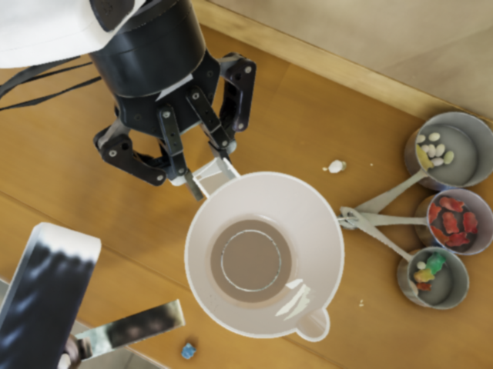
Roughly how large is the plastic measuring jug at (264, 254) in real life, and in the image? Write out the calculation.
True size ≈ 13.7 cm
Opposite edges: (256, 338), (272, 172)
Size in the image = √((272 − 256)² + (338 − 172)²) = 167 px
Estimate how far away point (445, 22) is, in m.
0.34
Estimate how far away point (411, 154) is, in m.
0.43
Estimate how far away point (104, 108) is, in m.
0.47
